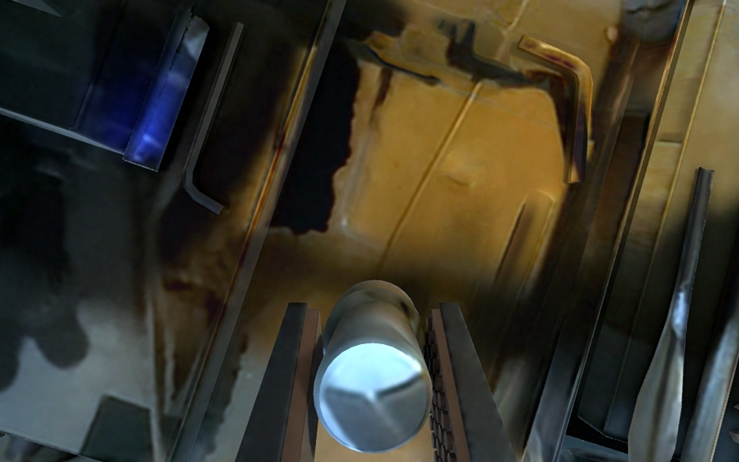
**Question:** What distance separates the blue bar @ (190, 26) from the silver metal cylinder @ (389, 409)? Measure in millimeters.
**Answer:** 199 millimetres

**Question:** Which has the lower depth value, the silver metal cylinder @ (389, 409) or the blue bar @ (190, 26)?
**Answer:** the silver metal cylinder

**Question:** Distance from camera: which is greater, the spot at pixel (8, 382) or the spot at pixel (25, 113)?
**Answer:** the spot at pixel (8, 382)

